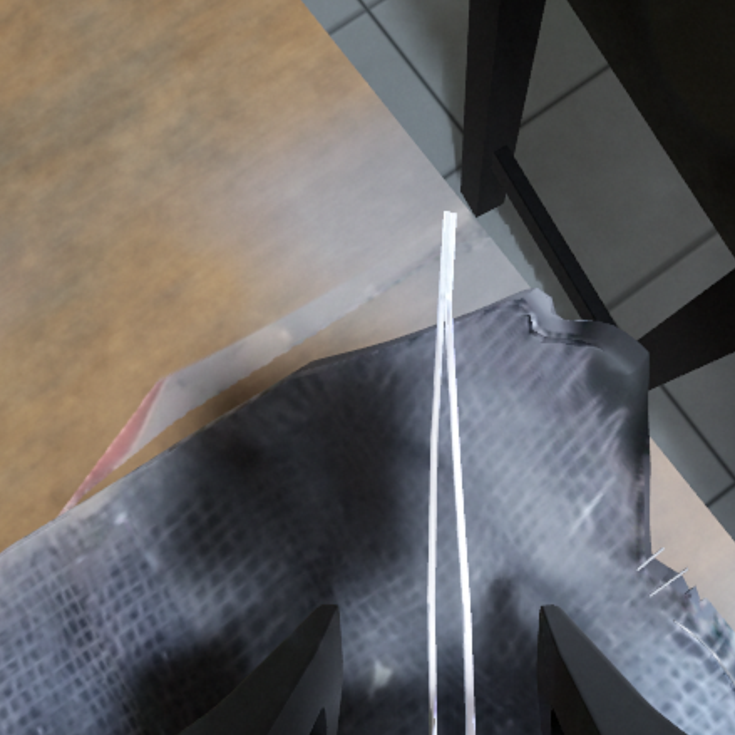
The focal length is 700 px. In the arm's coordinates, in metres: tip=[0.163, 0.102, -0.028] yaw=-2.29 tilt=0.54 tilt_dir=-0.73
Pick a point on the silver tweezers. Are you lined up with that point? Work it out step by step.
Silver tweezers: at (446, 272)
Going straight down, the gripper lands at: (441, 602)
Offset right in the picture: about 0.001 m
Offset up in the picture: about 0.067 m
Picture right, in the arm's axes = (cos(yaw), sin(yaw)) = (cos(-2.29), sin(-2.29)) = (-0.659, -0.752)
Picture up, in the arm's axes = (-sin(yaw), cos(yaw)) = (0.752, -0.659)
Move = offset right * picture right + offset up * picture up = 0.001 * (-0.659, -0.752) + 0.067 * (0.752, -0.659) = (0.050, -0.045) m
Goal = tip + move = (0.163, 0.102) + (0.050, -0.045) = (0.213, 0.057) m
Distance to move = sqrt(0.050^2 + (-0.045)^2) = 0.067 m
Lined up (within 0.02 m)? 0.067 >= 0.02, so no
